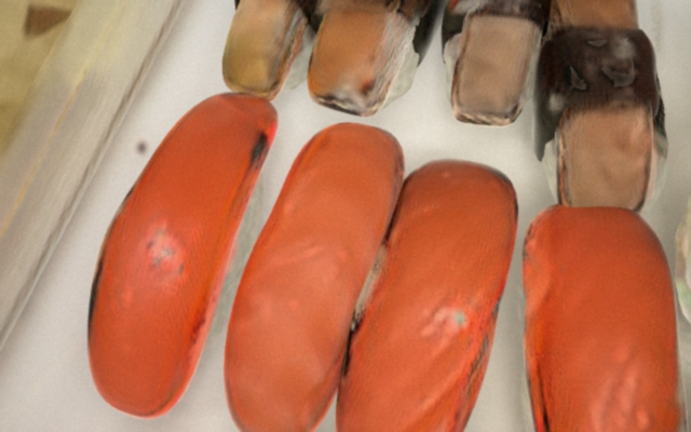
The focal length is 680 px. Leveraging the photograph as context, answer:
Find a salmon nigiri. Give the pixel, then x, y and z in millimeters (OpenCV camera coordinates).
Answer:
(185,286), at (-29, 13, 125)

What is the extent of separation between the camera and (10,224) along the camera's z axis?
0.487ft

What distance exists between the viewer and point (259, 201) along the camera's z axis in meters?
0.14

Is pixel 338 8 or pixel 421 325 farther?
pixel 338 8

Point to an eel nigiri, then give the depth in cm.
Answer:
(574, 142), 13.1 cm

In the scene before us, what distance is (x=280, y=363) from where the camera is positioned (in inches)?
4.74

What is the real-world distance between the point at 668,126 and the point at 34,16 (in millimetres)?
158

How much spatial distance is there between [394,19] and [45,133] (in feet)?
0.26

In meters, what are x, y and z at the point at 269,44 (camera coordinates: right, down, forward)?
(-0.017, -0.038, 0.153)

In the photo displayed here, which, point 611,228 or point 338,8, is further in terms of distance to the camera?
point 338,8

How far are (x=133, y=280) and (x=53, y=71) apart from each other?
52mm

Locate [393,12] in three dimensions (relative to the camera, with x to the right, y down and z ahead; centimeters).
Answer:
(1.1, -4.5, 15.0)

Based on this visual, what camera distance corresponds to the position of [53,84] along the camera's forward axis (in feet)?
0.47

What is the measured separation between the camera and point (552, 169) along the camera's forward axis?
0.470 ft

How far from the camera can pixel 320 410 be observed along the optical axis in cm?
12.1

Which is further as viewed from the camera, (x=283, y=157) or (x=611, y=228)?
(x=283, y=157)

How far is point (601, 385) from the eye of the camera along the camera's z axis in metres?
0.11

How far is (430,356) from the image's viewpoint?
0.379 feet

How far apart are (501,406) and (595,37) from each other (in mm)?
76
